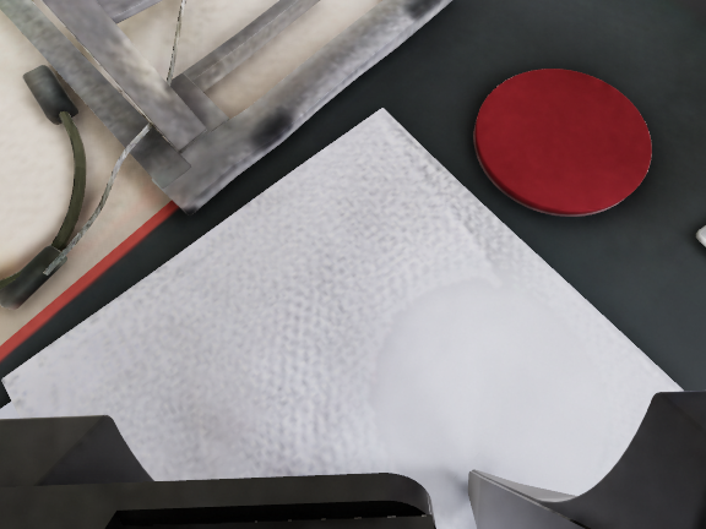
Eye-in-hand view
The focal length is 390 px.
What's the range from the camera to the red round coaster near (595,151)? Measure in cm.
Answer:
18
Does the gap between the lens and the spot at pixel (449,247) exceed 40 centimeters?
Answer:
no
Say the depth of the grey metal laptop stand near (217,154). Measure in cm.
Answer:
20
How far into the scene is the spot at pixel (412,285), counting from the camera? Measure in cm.
Answer:
17
Who's closer to the camera, the spot at pixel (604,394) or the spot at pixel (606,94)?
Answer:
spot at pixel (604,394)
What's the spatial distance between the grey metal laptop stand near (217,154) and the red round coaster near (595,151)? Measure in cm.
Answer:
19
distance camera the spot at pixel (436,287)
Measure in cm.
Answer:
17
What distance is the spot at pixel (185,401) from the camera at? Measure in cm.
Answer:
16
